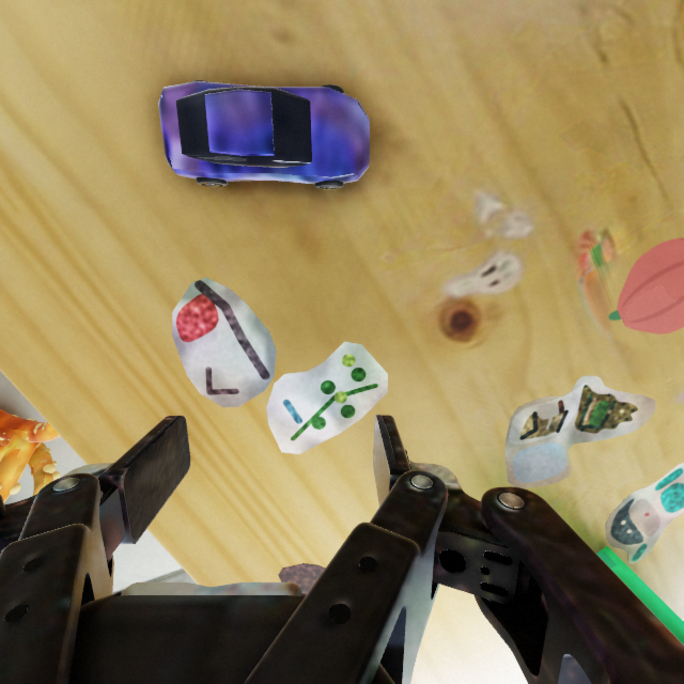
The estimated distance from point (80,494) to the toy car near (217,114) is 4.7 inches.
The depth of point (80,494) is 3.0 inches.
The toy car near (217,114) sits 4.7 inches from the camera.
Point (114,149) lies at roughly 5.4 inches from the camera.
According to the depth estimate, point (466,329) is 6.3 inches from the camera.
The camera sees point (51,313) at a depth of 6.0 inches.
